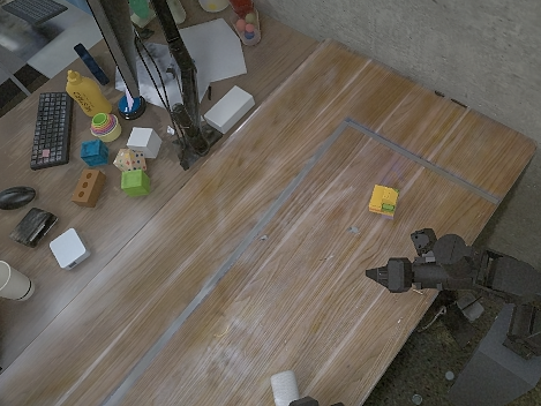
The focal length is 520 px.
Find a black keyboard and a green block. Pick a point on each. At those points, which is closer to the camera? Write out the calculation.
Black keyboard: pixel (51, 123), depth: about 162.9 cm
Green block: pixel (133, 187), depth: about 146.2 cm
Depths: 146.2 < 162.9
Answer: green block
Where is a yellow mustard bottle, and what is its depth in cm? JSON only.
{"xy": [85, 85], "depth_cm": 153.4}
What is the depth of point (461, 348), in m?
2.026
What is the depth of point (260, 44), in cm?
174.5
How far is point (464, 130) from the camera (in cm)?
145.8
